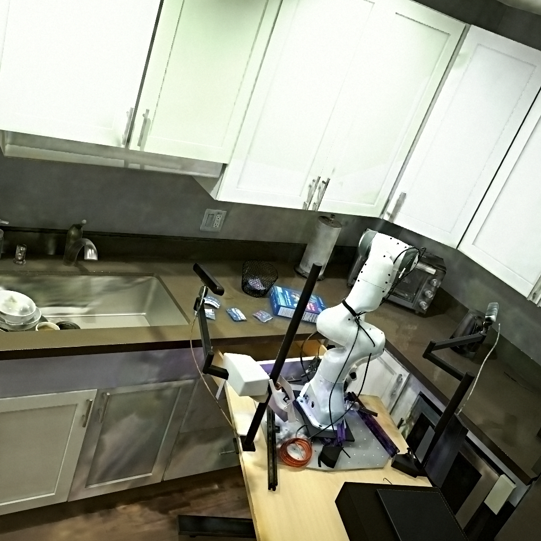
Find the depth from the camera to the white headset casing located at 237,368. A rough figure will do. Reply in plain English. Roughly 1.9 m.
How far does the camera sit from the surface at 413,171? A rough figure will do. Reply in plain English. Depth: 2.8 m.
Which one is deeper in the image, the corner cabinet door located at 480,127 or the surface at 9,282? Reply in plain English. the corner cabinet door located at 480,127
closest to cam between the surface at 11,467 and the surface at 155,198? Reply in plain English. It looks like the surface at 11,467 is nearer.
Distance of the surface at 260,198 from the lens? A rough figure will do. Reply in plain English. About 2.5 m.
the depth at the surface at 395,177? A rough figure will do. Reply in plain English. I'd estimate 2.8 m.
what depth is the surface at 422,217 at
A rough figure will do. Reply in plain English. Looks like 2.9 m.
